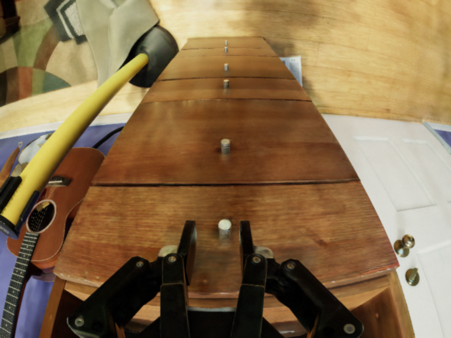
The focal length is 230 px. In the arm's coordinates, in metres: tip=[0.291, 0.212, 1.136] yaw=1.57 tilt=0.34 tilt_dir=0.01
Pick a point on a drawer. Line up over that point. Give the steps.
Drawer: pixel (195, 148)
Spot straight below the gripper: (223, 28)
Offset right in the picture ≈ -0.035 m
Offset up in the picture ≈ -0.044 m
Picture right, in the arm's axes = (cos(yaw), sin(yaw)) = (cos(1.57), sin(1.57)) = (0.001, 1.000)
Picture up, in the arm's axes = (-sin(yaw), cos(yaw)) = (-1.000, 0.001)
Move = offset right · picture right + offset up · picture up = -0.035 · (0.001, 1.000) + (-0.044) · (-1.000, 0.001) = (0.044, -0.035) m
New position = tip + move = (0.291, 0.212) + (0.044, -0.035) = (0.335, 0.177) m
Distance to move = √(0.044² + (-0.035)²) = 0.056 m
Lined up to begin with (within 0.02 m)? 0.056 ≥ 0.02, so no
